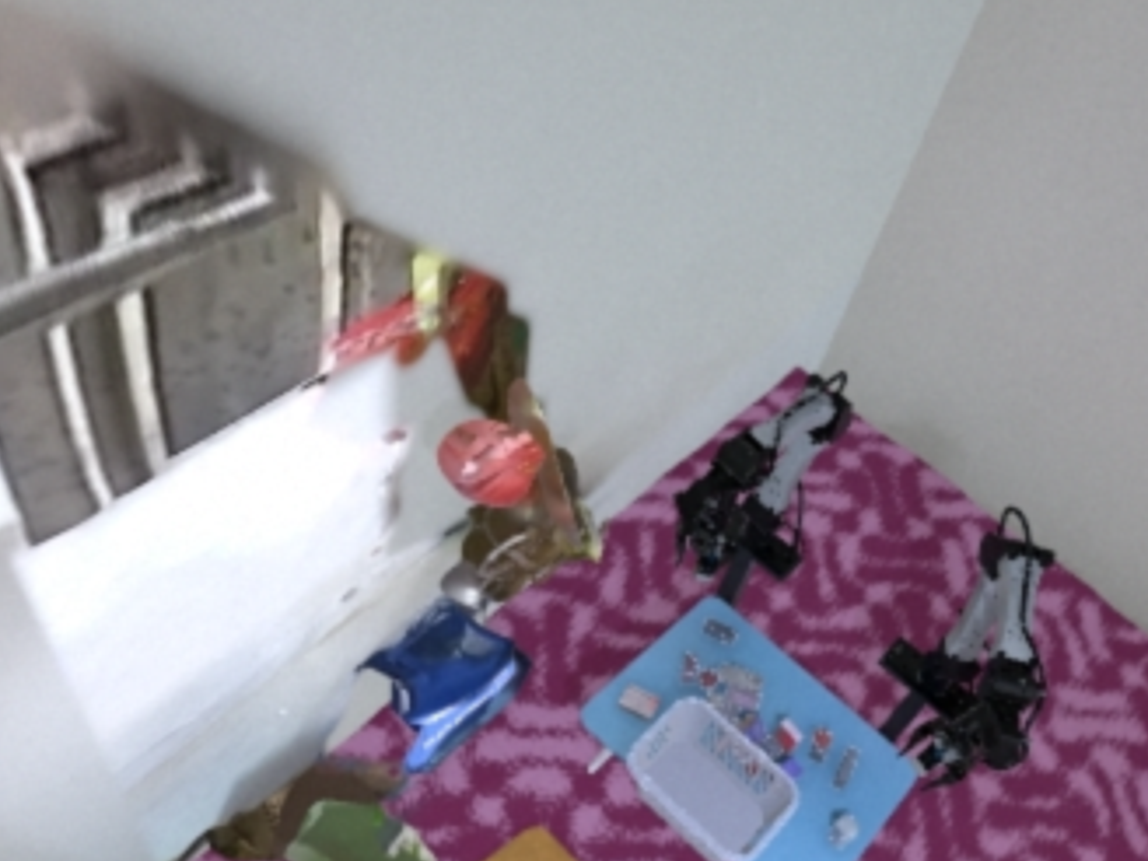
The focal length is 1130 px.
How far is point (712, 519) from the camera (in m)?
1.946
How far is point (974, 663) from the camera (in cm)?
209.4
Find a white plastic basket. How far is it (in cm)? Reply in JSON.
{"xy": [677, 789], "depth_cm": 211.2}
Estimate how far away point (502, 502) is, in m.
1.695
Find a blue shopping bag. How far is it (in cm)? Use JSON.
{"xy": [432, 698], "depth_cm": 219.3}
